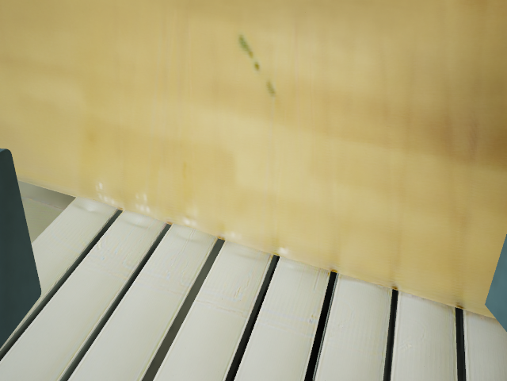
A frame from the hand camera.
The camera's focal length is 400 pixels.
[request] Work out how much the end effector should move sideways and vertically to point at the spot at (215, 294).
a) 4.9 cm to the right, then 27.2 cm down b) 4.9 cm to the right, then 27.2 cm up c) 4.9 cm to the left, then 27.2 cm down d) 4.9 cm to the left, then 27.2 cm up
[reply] c
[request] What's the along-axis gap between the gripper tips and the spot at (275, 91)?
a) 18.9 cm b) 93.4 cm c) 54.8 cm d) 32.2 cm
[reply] d
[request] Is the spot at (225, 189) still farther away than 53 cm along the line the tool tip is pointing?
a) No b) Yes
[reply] a
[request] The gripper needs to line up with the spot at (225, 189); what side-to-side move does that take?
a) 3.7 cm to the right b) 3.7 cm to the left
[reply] b
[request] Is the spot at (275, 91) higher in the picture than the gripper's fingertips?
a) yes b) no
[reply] a
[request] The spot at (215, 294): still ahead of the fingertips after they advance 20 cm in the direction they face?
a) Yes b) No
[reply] a
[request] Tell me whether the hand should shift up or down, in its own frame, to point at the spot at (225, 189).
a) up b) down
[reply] b
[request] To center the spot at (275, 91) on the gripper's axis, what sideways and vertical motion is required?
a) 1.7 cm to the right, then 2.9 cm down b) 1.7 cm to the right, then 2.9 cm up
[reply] a
